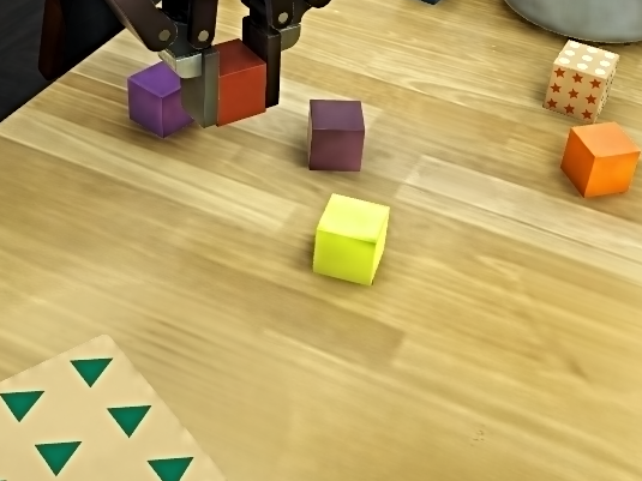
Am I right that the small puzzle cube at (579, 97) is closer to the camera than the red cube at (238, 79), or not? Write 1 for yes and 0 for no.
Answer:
0
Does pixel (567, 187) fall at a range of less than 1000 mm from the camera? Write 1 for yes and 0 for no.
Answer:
1
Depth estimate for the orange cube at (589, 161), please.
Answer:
~499 mm
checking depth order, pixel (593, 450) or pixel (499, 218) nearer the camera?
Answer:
Pixel (593, 450)
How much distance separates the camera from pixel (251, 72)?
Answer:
~447 mm
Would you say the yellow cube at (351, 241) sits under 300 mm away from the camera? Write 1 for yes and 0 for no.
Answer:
0
